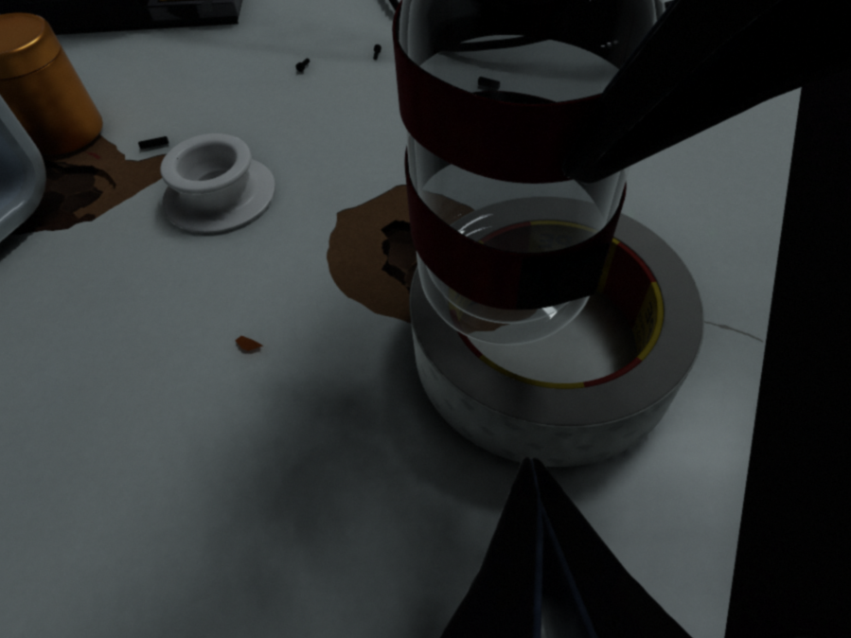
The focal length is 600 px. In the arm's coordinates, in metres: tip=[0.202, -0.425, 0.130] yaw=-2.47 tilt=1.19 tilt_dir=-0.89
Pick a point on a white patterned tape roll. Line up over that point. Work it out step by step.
White patterned tape roll: at (646, 277)
Going straight down, the gripper lands at: (508, 564)
Gap right in the image ≈ 0.059 m
Gap up in the image ≈ 0.103 m
Image right, in the arm's axes = (cos(yaw), sin(yaw)) = (cos(-2.47), sin(-2.47)) = (-0.783, -0.622)
Image up, in the arm's axes = (-sin(yaw), cos(yaw)) = (0.622, -0.783)
Move = gap right · image right + gap up · image up = 0.059 · (-0.783, -0.622) + 0.103 · (0.622, -0.783) = (0.018, -0.117) m
New position = tip + move = (0.202, -0.425) + (0.018, -0.117) = (0.220, -0.542) m
Distance to move = √(0.018² + (-0.117)²) = 0.118 m
Lined up before the move (within 0.02 m)? 0.118 ≥ 0.02, so no
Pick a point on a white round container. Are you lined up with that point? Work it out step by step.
White round container: at (206, 163)
Going straight down, the gripper lands at: (508, 564)
Gap right in the image ≈ -0.152 m
Gap up in the image ≈ 0.201 m
Image right, in the arm's axes = (cos(yaw), sin(yaw)) = (cos(-2.47), sin(-2.47)) = (-0.783, -0.622)
Image up, in the arm's axes = (-sin(yaw), cos(yaw)) = (0.622, -0.783)
Move = gap right · image right + gap up · image up = -0.152 · (-0.783, -0.622) + 0.201 · (0.622, -0.783) = (0.244, -0.063) m
New position = tip + move = (0.202, -0.425) + (0.244, -0.063) = (0.446, -0.488) m
Distance to move = √(0.244² + (-0.063)²) = 0.252 m
Lined up (within 0.02 m)? 0.252 ≥ 0.02, so no
